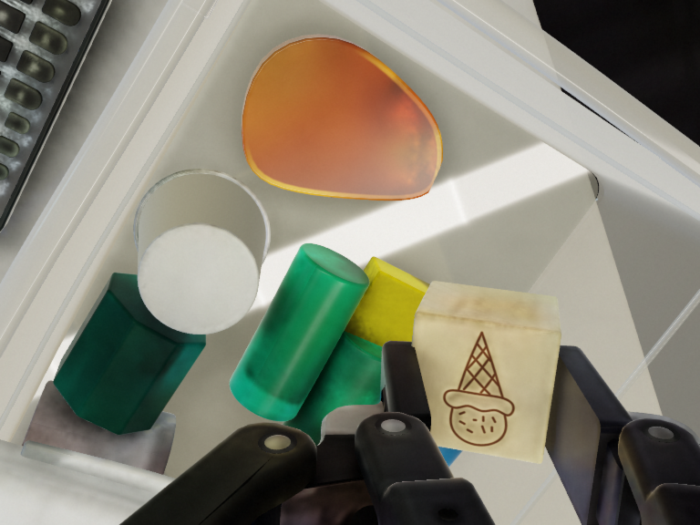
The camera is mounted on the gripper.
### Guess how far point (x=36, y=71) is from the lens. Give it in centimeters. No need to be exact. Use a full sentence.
The estimated depth of point (x=36, y=71) from the camera is 24 cm.

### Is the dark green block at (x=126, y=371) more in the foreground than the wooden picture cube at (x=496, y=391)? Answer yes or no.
No.

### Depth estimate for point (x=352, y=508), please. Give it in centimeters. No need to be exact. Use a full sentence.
The camera sees point (x=352, y=508) at a depth of 12 cm.

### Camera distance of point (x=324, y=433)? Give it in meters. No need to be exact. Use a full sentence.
Looking through the camera, point (x=324, y=433) is about 0.13 m away.

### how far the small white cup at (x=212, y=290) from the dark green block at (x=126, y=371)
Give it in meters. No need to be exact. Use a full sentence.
The distance of the small white cup at (x=212, y=290) from the dark green block at (x=126, y=371) is about 0.05 m.

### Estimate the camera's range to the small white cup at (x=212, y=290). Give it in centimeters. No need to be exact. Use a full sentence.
The depth of the small white cup at (x=212, y=290) is 25 cm.

